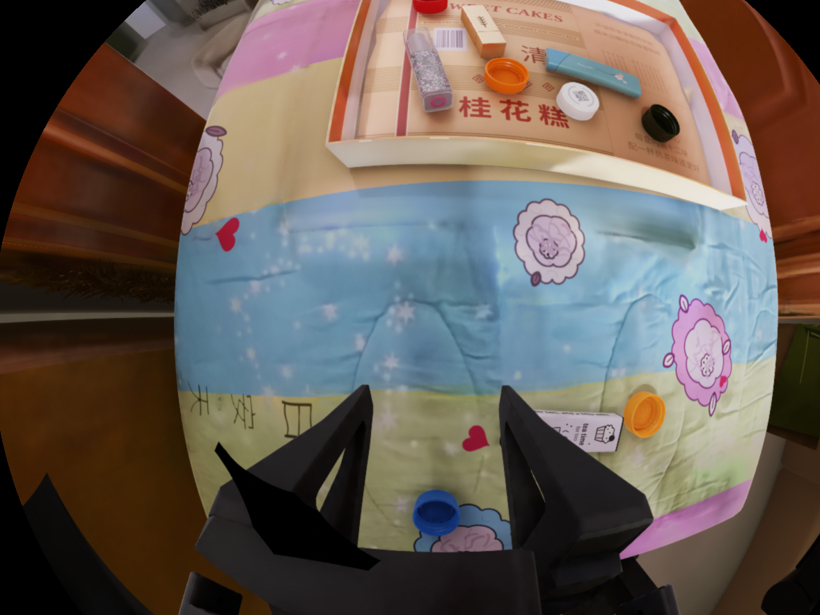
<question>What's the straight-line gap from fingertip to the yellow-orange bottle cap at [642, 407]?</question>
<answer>155 mm</answer>
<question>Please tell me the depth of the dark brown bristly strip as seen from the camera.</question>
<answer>135 mm</answer>
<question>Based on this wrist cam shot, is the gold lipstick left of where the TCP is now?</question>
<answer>no</answer>
